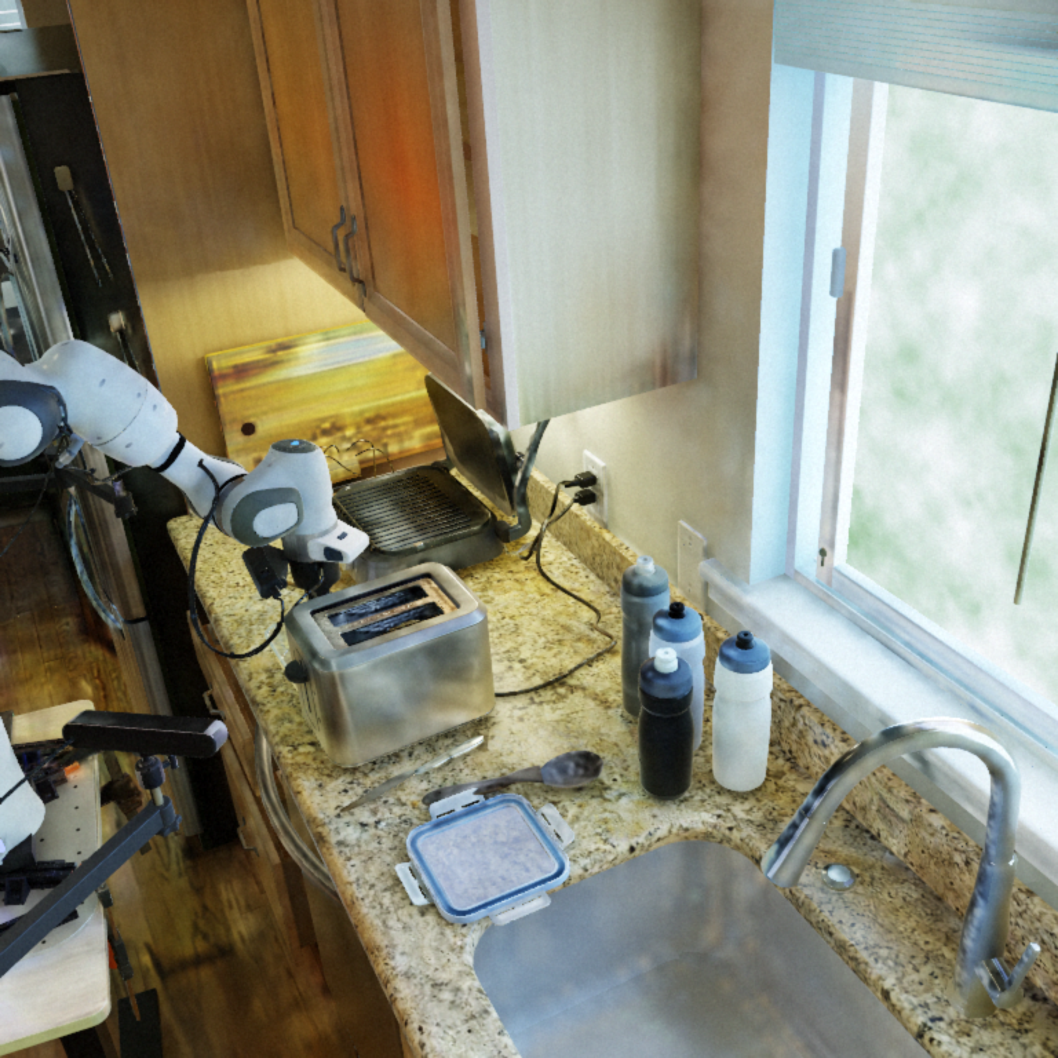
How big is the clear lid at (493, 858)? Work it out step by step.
Physical span ≈ 21.5 cm
Edges: (406, 846), (568, 870)
Span in pixels = √((568 - 406)² + (870 - 846)²) = 164 px
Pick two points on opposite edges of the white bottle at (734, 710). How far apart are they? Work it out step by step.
Physical span ≈ 7.6 cm
Edges: (712, 709), (771, 712)
Span in pixels = √((771 - 712)² + (712 - 709)²) = 59 px
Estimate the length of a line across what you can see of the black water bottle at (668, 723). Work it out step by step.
Physical span ≈ 7.2 cm
Edges: (638, 723), (693, 723)
Span in pixels = 693 - 638 = 55 px
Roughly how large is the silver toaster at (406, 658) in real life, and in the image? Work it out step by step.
Physical span ≈ 29.1 cm
Edges: (299, 695), (488, 631)
Span in pixels = √((488 - 299)² + (695 - 631)²) = 200 px
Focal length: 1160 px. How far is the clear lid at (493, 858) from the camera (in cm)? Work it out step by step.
Distance from the camera = focal length × physical span / span in pixels = 1160 × 21.5 / 164 = 152.1 cm
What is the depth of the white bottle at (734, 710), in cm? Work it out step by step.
Distance from the camera = focal length × physical span / span in pixels = 1160 × 7.6 / 59 = 149.4 cm
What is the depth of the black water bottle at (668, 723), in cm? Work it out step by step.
Distance from the camera = focal length × physical span / span in pixels = 1160 × 7.2 / 55 = 151.9 cm
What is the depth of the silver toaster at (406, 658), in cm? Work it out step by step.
Distance from the camera = focal length × physical span / span in pixels = 1160 × 29.1 / 200 = 168.8 cm
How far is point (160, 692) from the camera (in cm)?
254.3
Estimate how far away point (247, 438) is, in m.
2.313
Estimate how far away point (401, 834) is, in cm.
154.1
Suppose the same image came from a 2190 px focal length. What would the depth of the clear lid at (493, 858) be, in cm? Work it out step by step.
Distance from the camera = focal length × physical span / span in pixels = 2190 × 21.5 / 164 = 287.1 cm
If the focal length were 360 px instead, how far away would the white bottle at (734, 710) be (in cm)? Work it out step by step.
Distance from the camera = focal length × physical span / span in pixels = 360 × 7.6 / 59 = 46.4 cm
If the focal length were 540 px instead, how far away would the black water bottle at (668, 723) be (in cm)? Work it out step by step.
Distance from the camera = focal length × physical span / span in pixels = 540 × 7.2 / 55 = 70.7 cm
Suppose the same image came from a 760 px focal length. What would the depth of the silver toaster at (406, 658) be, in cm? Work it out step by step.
Distance from the camera = focal length × physical span / span in pixels = 760 × 29.1 / 200 = 110.6 cm
